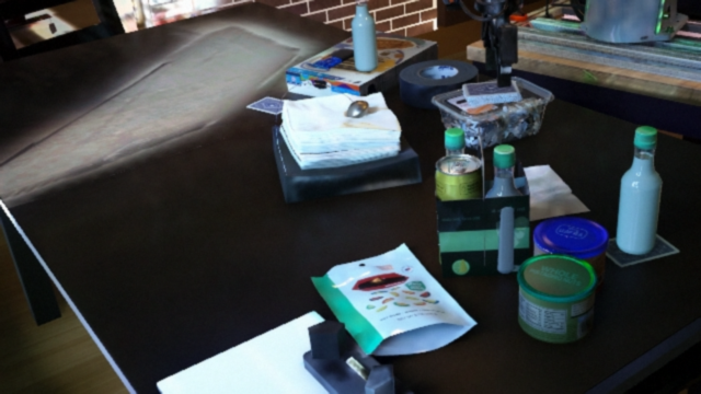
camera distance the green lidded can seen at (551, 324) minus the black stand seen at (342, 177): -0.35 m
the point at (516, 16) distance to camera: 1.66 m
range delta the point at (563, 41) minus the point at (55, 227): 0.34 m
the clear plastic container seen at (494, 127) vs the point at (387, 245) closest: The point at (387, 245)
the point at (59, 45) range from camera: 2.29 m
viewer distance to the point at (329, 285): 0.98 m
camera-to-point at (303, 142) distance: 1.20 m
